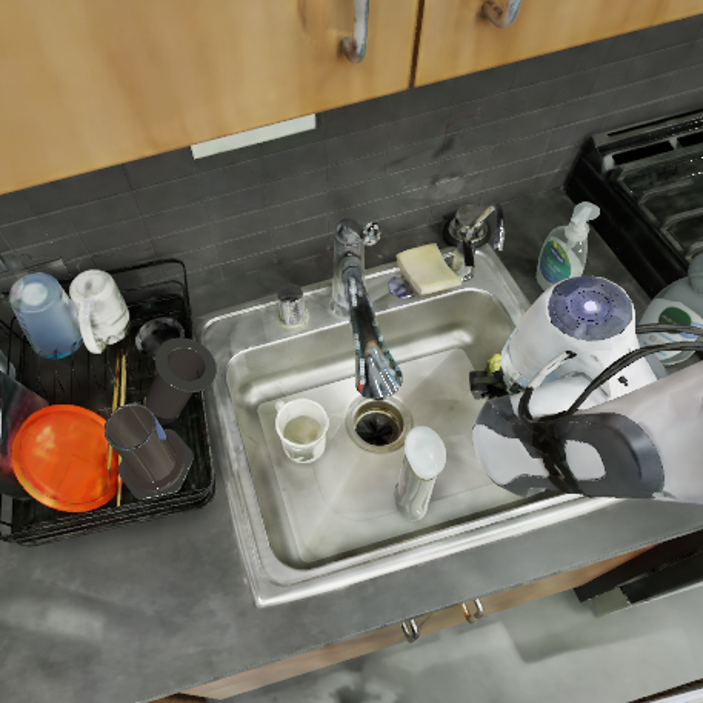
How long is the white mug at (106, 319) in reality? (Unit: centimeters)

11.8 cm

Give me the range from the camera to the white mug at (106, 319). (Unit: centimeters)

88.2 cm

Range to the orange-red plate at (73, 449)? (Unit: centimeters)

80.2 cm

